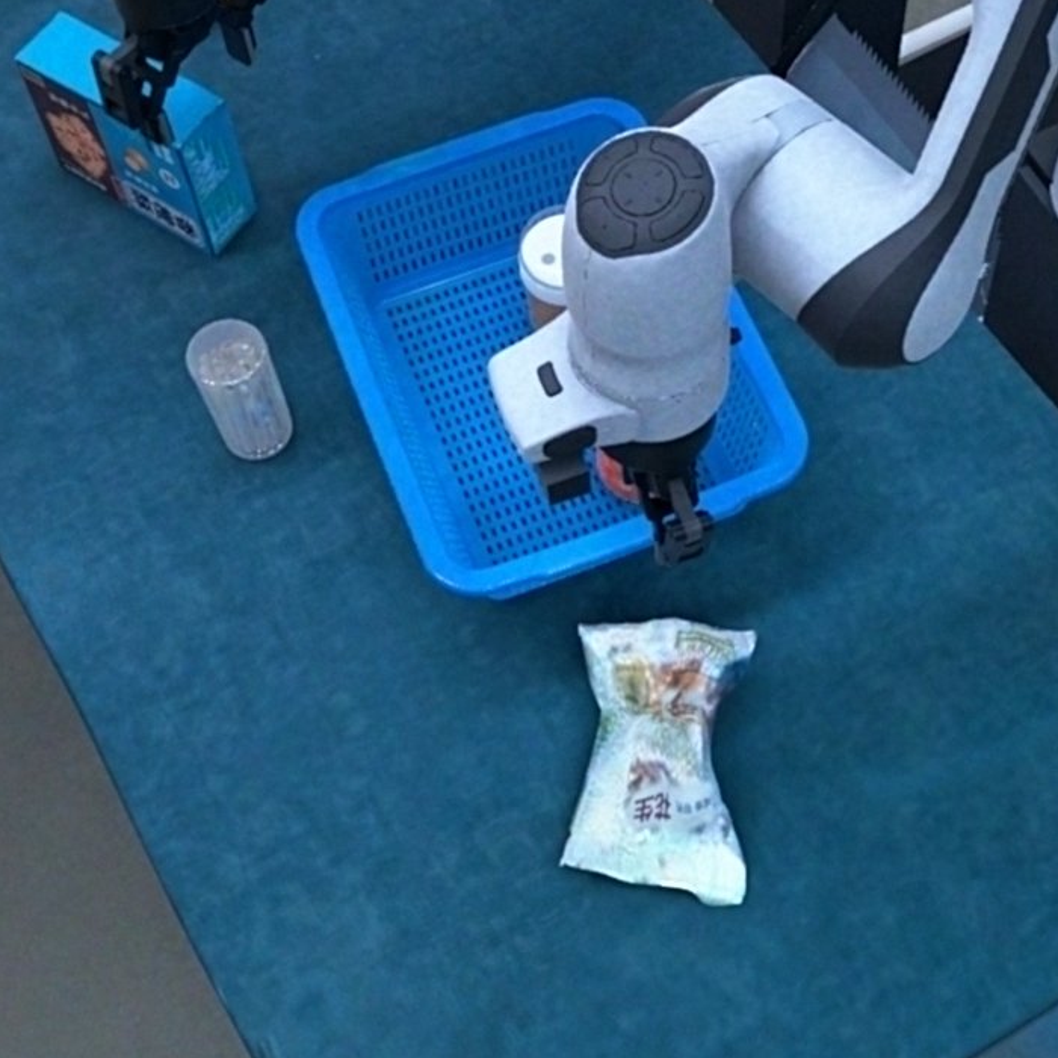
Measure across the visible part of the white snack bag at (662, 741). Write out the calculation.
True size ≈ 17.1 cm
Opposite edges: (651, 883), (673, 618)
Apparent size = √((673 - 651)² + (883 - 618)²) = 266 px
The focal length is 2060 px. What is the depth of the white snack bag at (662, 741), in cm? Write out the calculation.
Depth = focal length × true size / apparent size = 2060 × 17.1 / 266 = 132.4 cm
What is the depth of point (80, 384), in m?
1.550
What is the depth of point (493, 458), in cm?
149.5
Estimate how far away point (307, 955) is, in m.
1.319
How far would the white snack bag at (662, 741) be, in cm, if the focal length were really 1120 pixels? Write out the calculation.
Depth = focal length × true size / apparent size = 1120 × 17.1 / 266 = 72.0 cm
